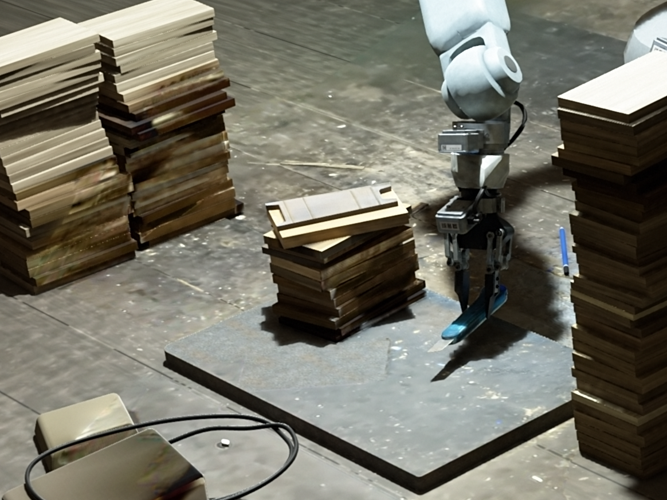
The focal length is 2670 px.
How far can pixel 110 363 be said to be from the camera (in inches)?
142.63

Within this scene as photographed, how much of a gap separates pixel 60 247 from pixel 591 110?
3.587 feet

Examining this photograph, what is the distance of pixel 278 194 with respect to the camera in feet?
13.49

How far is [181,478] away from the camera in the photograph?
3.10 metres

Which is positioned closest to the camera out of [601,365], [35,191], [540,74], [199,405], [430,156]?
[601,365]

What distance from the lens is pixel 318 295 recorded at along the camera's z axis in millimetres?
3542

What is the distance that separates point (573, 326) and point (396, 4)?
177.6 cm

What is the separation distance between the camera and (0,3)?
517.7 cm

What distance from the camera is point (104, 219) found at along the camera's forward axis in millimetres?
3900

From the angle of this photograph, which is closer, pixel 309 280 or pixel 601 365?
pixel 601 365

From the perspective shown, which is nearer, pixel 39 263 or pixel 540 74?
pixel 39 263

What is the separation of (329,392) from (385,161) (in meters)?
0.84

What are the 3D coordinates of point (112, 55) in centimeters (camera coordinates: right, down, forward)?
(-32.0, -28.2, 386.4)

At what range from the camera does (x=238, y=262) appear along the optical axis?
388.3cm

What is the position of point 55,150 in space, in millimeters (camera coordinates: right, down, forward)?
(-400, -143, 3845)

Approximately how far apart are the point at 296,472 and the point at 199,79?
850 millimetres

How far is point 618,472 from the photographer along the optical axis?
10.406 ft

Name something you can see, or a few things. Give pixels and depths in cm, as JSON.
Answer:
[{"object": "lined board", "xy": [295, 217], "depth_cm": 354.0}, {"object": "blue utility knife", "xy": [473, 317], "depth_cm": 345.5}]
